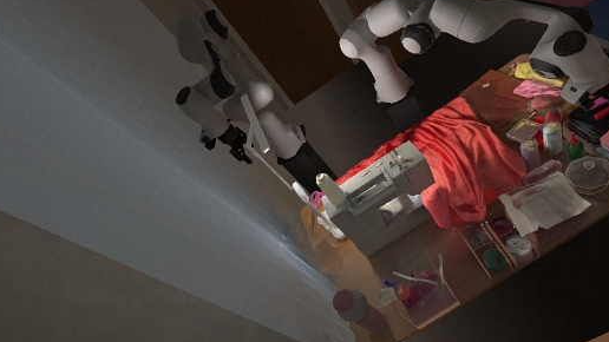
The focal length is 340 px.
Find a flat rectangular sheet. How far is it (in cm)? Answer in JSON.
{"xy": [486, 99], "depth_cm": 144.1}
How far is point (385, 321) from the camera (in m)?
1.105
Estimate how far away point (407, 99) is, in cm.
155.2
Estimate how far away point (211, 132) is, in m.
1.197
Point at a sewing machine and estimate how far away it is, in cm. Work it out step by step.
Location: (371, 211)
Edge pixels: (341, 230), (431, 171)
Apparent span = sqrt((431 - 341)^2 + (230 - 171)^2) = 108 px
Actual span ≈ 35.2 cm
Distance = focal length * actual span / apparent span = 340 * 35.2 / 108 = 110.8 cm
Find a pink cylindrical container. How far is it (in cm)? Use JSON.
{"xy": [353, 300], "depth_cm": 94.4}
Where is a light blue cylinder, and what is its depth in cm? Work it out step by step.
Location: (549, 126)
Edge pixels: (551, 116), (551, 154)
Apparent span = 154 - 116 = 38 px
Actual span ≈ 13.2 cm
Distance = focal length * actual span / apparent span = 340 * 13.2 / 38 = 118.1 cm
